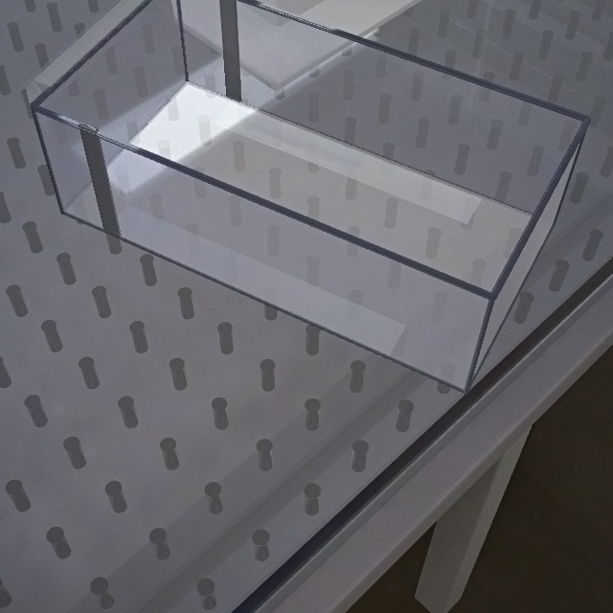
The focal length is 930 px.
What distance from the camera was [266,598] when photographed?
0.346 metres

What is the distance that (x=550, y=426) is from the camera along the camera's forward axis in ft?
4.013

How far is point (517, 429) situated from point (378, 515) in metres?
0.078

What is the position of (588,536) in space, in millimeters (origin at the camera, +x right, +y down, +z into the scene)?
(344, 281, 1131)

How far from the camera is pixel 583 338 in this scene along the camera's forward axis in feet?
1.440

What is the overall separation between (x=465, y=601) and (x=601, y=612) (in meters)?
0.158

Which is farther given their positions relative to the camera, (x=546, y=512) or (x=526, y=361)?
(x=546, y=512)

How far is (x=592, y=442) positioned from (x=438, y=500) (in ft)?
2.909

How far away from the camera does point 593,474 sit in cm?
118.2

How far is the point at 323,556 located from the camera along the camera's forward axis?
363 millimetres

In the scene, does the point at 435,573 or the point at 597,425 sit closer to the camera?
the point at 435,573

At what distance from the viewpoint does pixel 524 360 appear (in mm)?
413

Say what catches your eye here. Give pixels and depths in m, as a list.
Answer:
- clear container [236,116]: 0.444 m

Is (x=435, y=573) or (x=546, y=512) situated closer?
(x=435, y=573)

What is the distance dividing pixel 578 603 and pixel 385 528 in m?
0.799

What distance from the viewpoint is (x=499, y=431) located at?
40.8 cm

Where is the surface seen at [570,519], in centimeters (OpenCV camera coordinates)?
(32.6, 26.3, 114.4)

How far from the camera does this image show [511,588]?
109.1 centimetres
